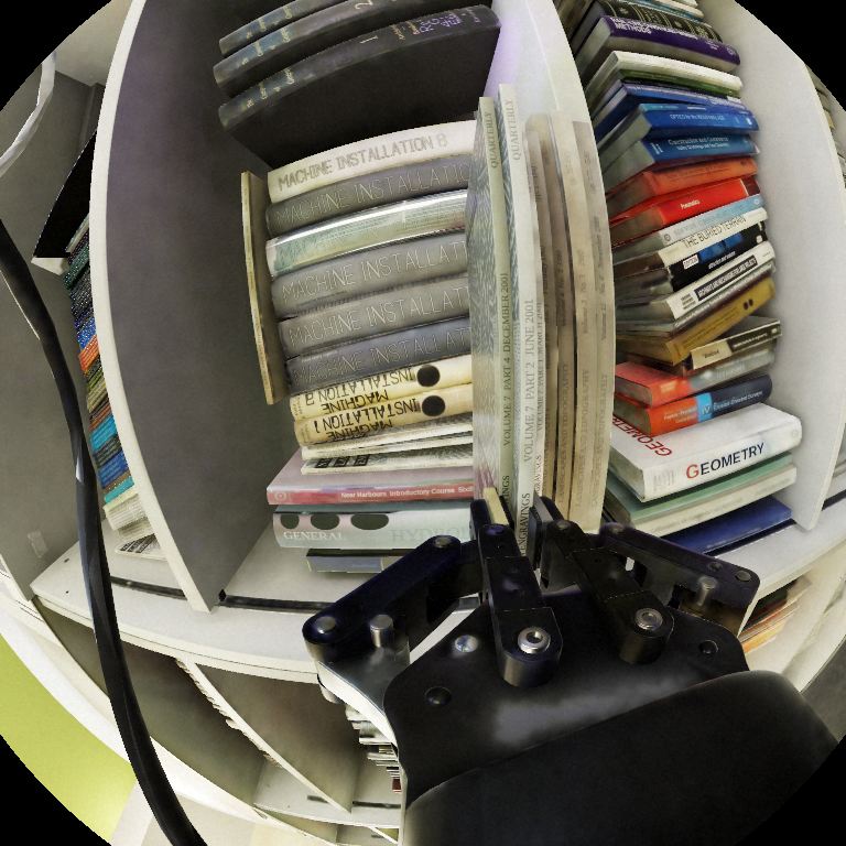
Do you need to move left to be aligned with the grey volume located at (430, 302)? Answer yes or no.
yes

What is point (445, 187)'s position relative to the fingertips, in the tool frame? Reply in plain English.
Should be 1 inch to the left, 9 inches up and 8 inches forward.

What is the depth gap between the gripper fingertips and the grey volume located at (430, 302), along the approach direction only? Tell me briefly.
Something like 8 inches.

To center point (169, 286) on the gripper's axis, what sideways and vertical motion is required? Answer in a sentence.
To line the gripper up with point (169, 286) in its own frame, it should move 12 inches left and 6 inches up.

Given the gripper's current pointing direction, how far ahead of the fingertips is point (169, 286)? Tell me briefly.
Roughly 6 inches ahead of the tips.

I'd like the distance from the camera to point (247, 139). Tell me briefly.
Approximately 10 inches.

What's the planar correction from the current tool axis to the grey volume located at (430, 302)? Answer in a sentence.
To center the grey volume located at (430, 302) on the tool axis, the gripper moves 2 inches left and 5 inches up.

